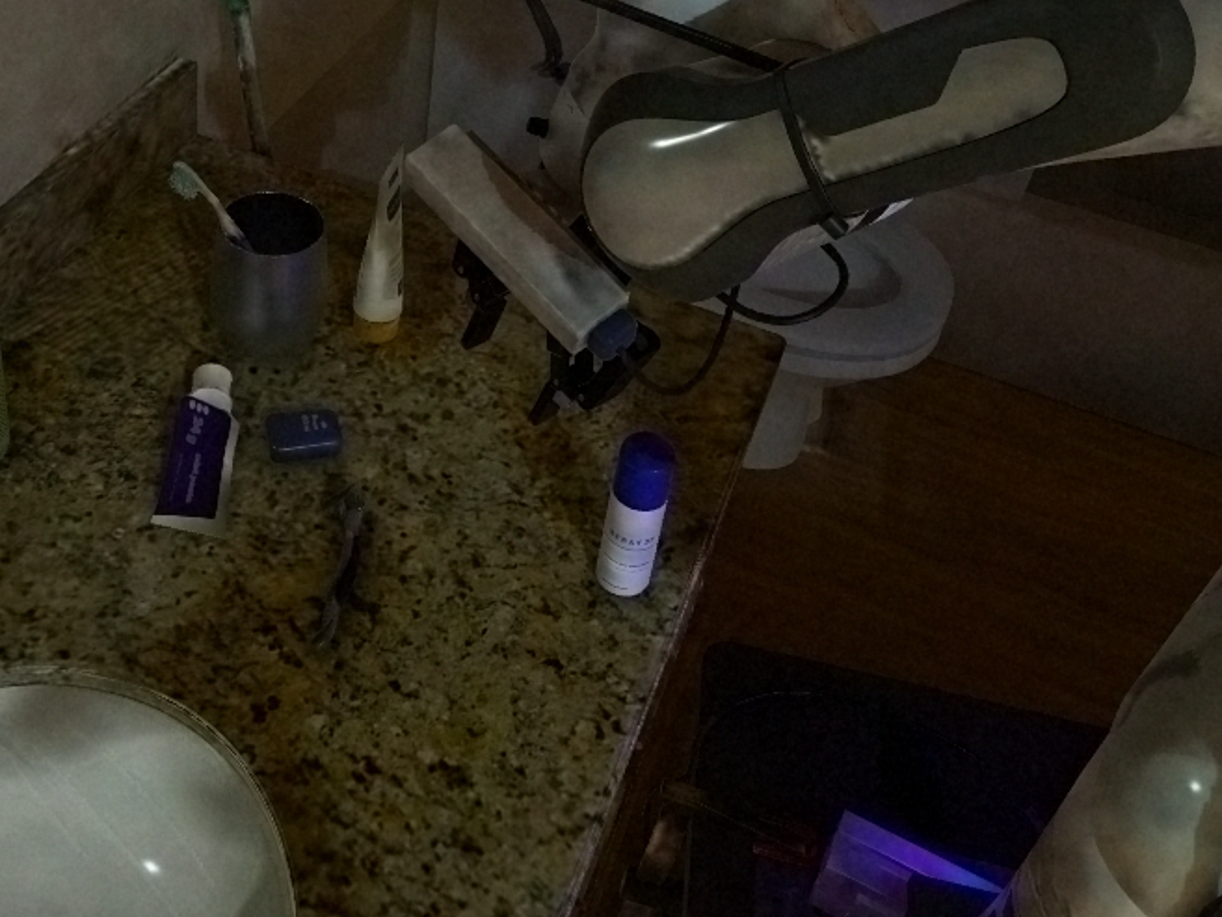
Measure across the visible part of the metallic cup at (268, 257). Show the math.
Real size ≈ 12.4 cm
Opposite edges: (268, 192), (268, 358)
Apparent size = 358 − 192 = 166 px
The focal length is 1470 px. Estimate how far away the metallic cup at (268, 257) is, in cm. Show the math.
Depth = focal length × real size ÷ apparent size = 1470 × 12.4 ÷ 166 = 109.8 cm
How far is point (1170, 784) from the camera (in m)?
0.532
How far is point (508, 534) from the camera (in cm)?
100.5
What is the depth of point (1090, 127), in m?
0.491
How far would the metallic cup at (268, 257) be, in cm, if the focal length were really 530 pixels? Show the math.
Depth = focal length × real size ÷ apparent size = 530 × 12.4 ÷ 166 = 39.6 cm
